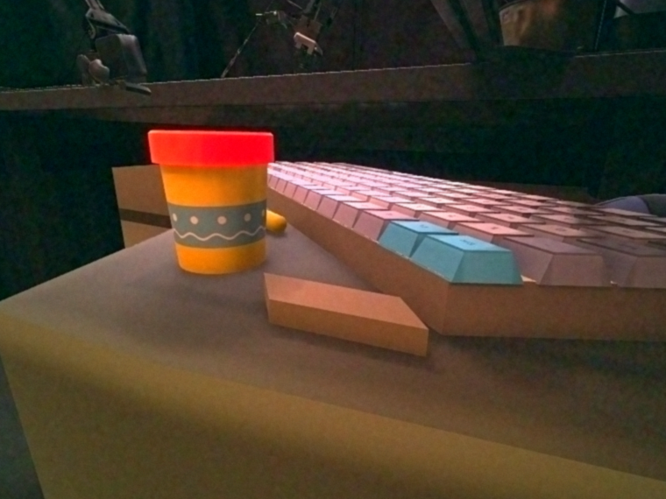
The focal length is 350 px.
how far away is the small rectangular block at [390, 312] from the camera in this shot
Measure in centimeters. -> about 9.3 centimeters
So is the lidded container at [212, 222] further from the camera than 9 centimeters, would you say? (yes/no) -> yes
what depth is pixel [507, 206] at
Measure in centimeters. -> about 15.1 centimeters
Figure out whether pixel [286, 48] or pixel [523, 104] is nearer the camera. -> pixel [523, 104]
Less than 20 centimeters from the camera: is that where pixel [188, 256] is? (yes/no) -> yes
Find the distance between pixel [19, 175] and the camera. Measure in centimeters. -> about 79.8 centimeters
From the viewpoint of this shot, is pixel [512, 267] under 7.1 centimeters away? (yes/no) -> no
